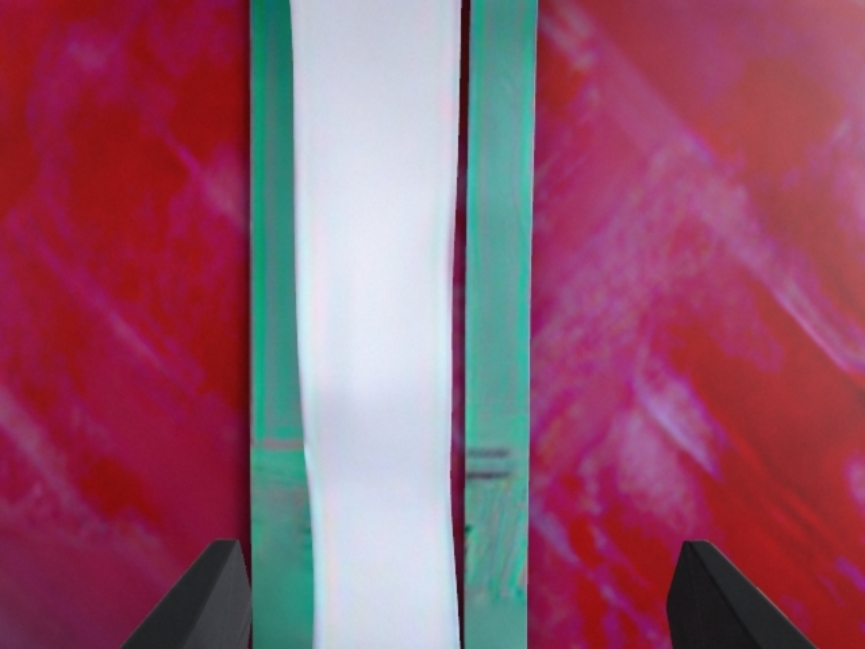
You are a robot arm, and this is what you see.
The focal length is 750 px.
What distance separates the point at [837, 8] from the camera? (Unit: cm) Just the number.
17.4

What distance separates the point at [604, 457] from the camera? (Unit: cm) Just the number.
18.2

What distance separates the point at [541, 253] from the camera? (Unit: cm) Just the number.
17.8

right of the claw: the point at [541, 253]?
yes

The point at [604, 457] left of the gripper?
no

Does the extended centerline of the gripper come within 5 cm of the point at [837, 8]?
no

